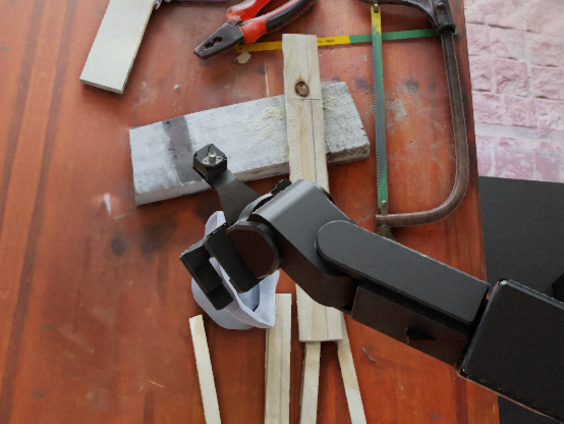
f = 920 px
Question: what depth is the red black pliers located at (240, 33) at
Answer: 121.6 cm.

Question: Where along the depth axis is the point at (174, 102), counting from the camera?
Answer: 118.3 cm.

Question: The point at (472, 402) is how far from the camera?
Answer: 105.5 cm.

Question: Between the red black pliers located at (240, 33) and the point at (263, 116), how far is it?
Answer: 13.7 cm.

